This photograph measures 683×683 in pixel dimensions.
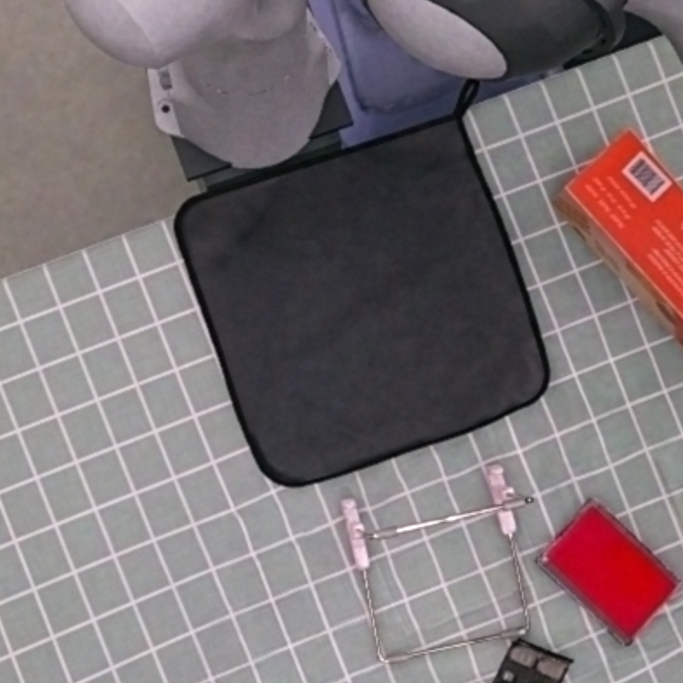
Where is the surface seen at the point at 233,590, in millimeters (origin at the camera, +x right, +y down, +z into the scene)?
(-102, 233, 1021)

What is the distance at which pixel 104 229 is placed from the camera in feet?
5.975

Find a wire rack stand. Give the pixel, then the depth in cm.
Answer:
[359, 553], 102.1 cm

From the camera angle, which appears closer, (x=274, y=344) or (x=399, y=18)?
(x=399, y=18)

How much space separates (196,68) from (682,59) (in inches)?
19.56

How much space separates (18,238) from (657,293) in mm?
1131

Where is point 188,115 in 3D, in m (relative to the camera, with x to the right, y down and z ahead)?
(-0.138, -0.202, 1.030)

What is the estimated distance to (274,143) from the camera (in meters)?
1.058

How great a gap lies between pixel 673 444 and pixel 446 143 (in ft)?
1.206

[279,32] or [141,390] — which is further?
[141,390]

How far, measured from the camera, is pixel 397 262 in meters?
1.072

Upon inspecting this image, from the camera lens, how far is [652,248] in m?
1.039

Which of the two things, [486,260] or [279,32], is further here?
[486,260]

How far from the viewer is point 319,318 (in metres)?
1.062

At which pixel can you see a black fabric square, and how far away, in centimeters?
[427, 311], 106.1 centimeters

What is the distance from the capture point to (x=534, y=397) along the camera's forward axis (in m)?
1.058

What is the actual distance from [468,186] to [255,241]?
213 mm

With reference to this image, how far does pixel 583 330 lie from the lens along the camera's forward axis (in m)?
1.073

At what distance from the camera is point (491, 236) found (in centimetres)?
107.4
